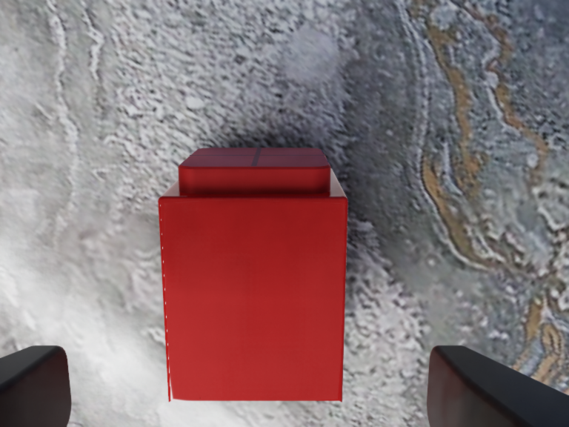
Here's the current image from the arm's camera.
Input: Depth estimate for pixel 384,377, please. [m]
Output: 0.139 m.
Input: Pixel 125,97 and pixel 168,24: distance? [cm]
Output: Roughly 1.8 cm.
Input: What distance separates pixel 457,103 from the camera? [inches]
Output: Approximately 4.8 in.
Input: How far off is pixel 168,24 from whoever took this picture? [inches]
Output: 4.7 in, roughly.
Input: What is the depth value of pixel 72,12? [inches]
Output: About 4.7 in from the camera.
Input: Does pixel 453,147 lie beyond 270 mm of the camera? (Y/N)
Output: N
